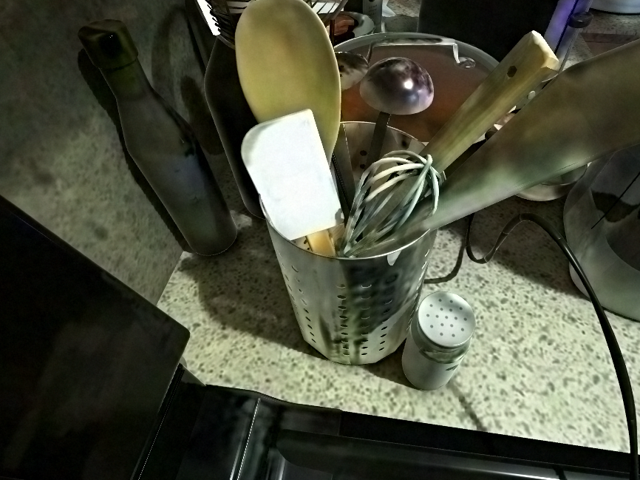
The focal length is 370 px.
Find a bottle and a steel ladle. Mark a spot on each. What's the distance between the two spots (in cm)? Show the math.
Bottle: pixel (182, 171), depth ≈ 31.8 cm
Steel ladle: pixel (400, 76), depth ≈ 26.2 cm
Offset across the image ≈ 19.3 cm
Depth offset = 31.8 − 26.2 = 5.6 cm
Straight-line distance = √(offset across the image² + depth offset²) = √(19.3² + 5.6²) = 20.1 cm
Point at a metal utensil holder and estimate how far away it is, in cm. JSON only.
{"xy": [406, 279], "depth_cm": 23.6}
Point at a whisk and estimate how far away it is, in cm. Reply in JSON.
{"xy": [434, 177], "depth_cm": 20.5}
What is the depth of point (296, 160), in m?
0.223
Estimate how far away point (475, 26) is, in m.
0.533
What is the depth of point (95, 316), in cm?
12.7
